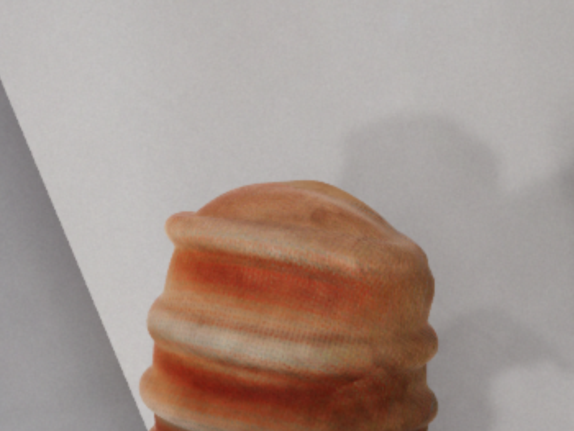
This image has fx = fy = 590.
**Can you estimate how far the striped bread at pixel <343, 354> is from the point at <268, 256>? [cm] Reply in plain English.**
A string stretched from the point at <268, 256> to the striped bread at pixel <343, 354> would measure 2.1 cm.

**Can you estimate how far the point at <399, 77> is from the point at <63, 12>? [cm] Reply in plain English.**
A string stretched from the point at <63, 12> to the point at <399, 77> would measure 16.2 cm.

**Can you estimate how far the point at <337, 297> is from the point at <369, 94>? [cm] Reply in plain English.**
A string stretched from the point at <369, 94> to the point at <337, 297> would measure 10.9 cm.

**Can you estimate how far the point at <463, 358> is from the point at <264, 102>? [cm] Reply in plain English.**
A string stretched from the point at <264, 102> to the point at <463, 358> would measure 11.2 cm.

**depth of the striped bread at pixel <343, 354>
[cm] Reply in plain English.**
From where the picture was taken, the striped bread at pixel <343, 354> is about 9.8 cm away.

